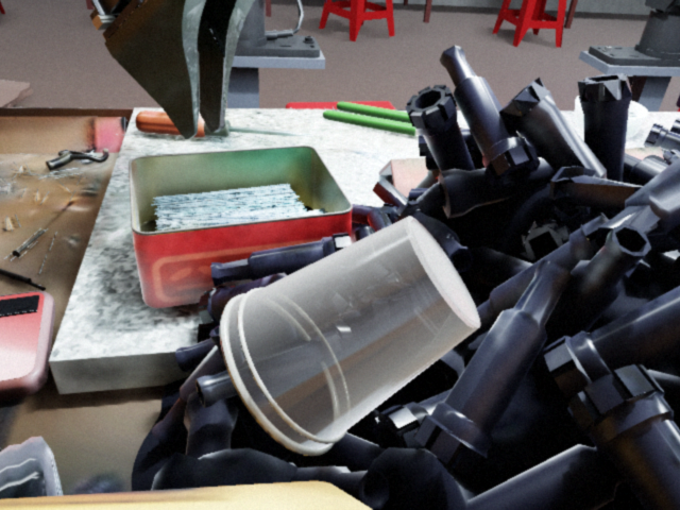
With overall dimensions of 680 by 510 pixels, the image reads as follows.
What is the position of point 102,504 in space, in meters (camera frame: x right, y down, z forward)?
(-0.062, 0.065, 0.150)

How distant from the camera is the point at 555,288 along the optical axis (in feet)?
0.625

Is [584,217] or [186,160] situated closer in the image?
[584,217]

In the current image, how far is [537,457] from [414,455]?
4.3 cm

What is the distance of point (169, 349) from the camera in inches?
11.94

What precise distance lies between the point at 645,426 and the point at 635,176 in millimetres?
162

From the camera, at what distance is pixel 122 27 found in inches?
14.97

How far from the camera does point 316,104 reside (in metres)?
1.423

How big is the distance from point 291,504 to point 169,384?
0.570 ft

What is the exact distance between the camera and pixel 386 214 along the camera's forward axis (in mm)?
355

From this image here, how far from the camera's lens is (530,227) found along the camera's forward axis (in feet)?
0.873

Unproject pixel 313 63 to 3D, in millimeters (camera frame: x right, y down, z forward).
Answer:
(-33, -246, 729)

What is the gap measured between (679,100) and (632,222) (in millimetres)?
1718

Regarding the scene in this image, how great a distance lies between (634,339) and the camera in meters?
0.168

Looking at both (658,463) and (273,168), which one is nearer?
(658,463)

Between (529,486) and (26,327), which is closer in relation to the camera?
(529,486)

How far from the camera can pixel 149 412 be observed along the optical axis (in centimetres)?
30.0
